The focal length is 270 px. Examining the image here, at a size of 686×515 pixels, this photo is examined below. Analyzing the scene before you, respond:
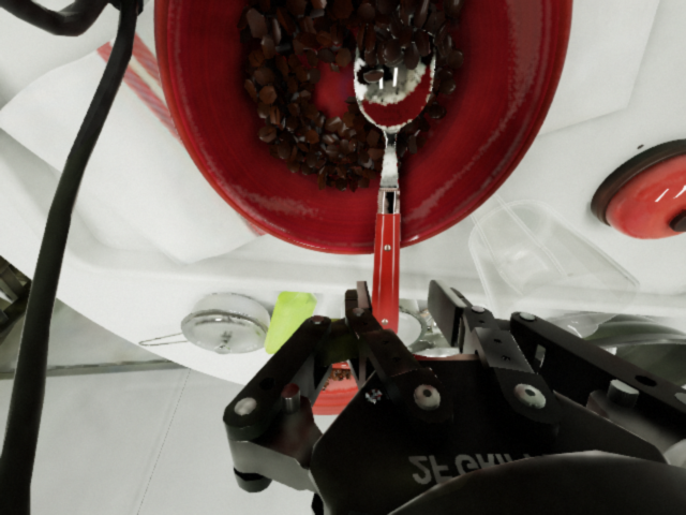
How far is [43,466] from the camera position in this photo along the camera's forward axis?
67.9 cm

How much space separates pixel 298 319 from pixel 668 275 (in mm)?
406

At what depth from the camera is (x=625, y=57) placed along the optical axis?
0.489 ft

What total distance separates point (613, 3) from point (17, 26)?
29.8 centimetres

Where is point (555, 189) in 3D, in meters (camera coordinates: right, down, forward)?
(0.168, -0.054, 0.215)

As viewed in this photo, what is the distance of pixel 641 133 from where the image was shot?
0.606ft

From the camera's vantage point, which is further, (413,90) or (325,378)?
(413,90)

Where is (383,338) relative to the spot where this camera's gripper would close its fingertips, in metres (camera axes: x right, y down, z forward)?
(-0.020, 0.005, -0.075)

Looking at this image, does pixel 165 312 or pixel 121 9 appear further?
pixel 165 312

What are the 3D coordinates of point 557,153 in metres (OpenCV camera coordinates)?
(0.153, -0.073, 0.194)

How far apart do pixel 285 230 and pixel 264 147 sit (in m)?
0.05

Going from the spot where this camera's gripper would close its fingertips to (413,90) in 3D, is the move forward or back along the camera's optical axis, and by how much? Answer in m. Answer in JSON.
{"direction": "back", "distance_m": 0.027}

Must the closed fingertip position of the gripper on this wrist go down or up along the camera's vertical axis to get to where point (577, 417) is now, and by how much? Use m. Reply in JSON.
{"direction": "down", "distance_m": 0.019}

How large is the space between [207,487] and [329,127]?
2.663 ft

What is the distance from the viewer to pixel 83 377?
83.3 centimetres

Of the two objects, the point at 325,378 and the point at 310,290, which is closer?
the point at 325,378

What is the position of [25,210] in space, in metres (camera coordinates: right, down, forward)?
(-0.214, -0.031, 0.183)

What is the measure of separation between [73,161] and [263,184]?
0.09m

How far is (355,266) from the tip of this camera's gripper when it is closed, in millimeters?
101

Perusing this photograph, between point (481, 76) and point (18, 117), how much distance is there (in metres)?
0.24

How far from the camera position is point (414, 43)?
0.411ft

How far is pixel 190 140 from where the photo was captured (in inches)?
4.79

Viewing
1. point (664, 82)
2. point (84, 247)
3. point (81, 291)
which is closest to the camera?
point (664, 82)

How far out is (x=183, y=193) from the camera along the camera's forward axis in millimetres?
195

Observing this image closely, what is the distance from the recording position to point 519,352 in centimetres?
8.9

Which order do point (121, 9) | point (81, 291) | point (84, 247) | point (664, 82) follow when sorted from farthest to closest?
point (81, 291) > point (84, 247) > point (664, 82) > point (121, 9)

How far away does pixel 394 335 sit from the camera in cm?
9.8
